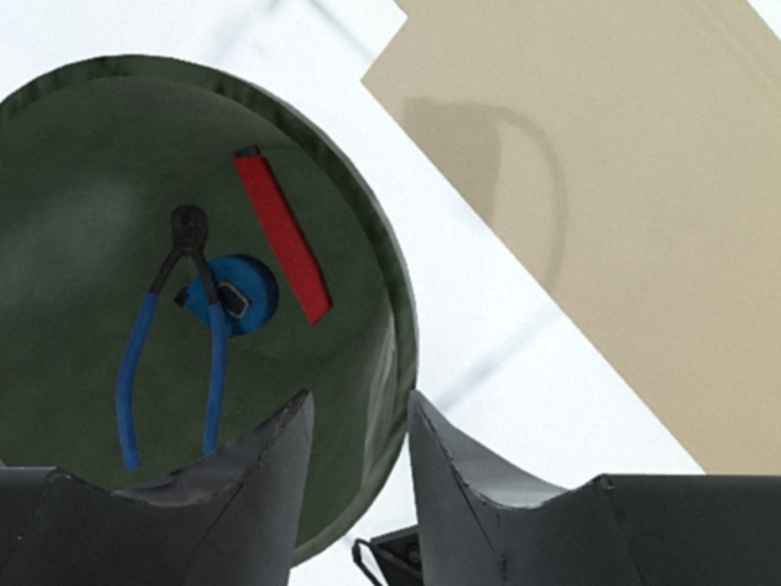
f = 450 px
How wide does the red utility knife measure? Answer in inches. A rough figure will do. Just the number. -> 1
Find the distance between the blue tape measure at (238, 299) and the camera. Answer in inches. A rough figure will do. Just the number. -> 13
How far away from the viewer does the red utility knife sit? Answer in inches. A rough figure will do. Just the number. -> 13
